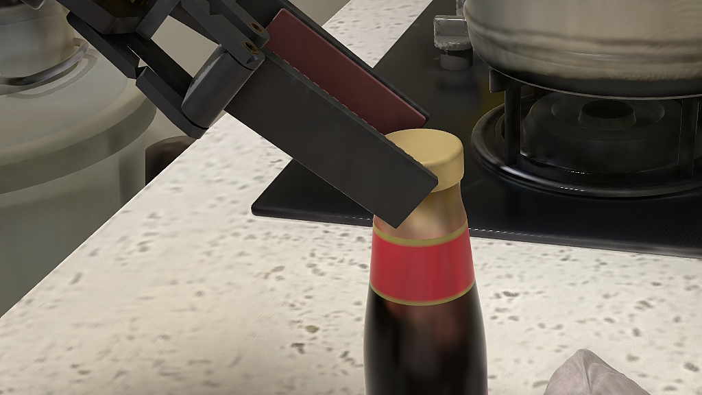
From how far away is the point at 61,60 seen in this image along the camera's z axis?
1803 millimetres

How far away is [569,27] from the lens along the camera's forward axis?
0.685m

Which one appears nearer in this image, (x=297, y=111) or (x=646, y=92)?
(x=297, y=111)

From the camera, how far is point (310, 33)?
0.405 metres

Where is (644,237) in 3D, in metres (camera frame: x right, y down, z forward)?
(0.188, 0.026, 0.704)

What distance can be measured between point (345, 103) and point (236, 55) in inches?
3.89

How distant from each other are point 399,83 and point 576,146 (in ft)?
0.784

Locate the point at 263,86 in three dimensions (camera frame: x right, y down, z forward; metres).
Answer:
(-0.028, -0.035, 0.350)

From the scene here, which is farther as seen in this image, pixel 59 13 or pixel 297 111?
pixel 59 13

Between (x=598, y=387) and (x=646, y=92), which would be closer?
(x=598, y=387)

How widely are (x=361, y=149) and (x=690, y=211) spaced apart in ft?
1.417

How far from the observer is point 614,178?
766mm

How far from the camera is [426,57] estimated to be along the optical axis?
1045mm

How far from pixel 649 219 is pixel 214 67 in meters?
0.466

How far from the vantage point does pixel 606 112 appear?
82.4 cm

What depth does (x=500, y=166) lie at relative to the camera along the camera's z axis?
31.44 inches

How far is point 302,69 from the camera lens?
411 mm
